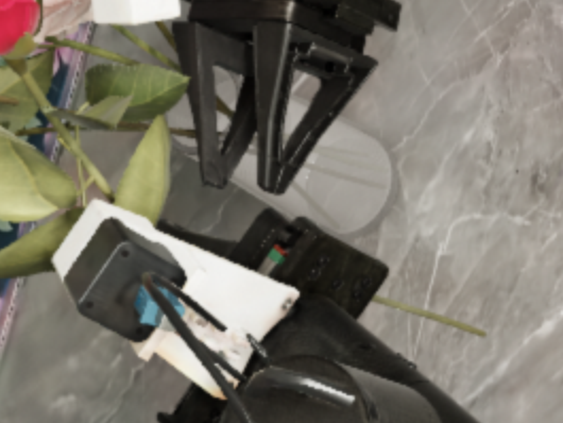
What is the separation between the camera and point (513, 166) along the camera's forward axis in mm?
975

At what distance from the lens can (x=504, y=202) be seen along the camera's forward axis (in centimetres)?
97.2

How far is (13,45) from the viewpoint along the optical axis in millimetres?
506

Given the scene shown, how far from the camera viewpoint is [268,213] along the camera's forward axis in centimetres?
56.2

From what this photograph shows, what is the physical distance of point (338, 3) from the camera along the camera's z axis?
0.630 meters

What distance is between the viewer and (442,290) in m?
0.981

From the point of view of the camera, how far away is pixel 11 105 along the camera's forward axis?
0.802m

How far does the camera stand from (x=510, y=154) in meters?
0.978
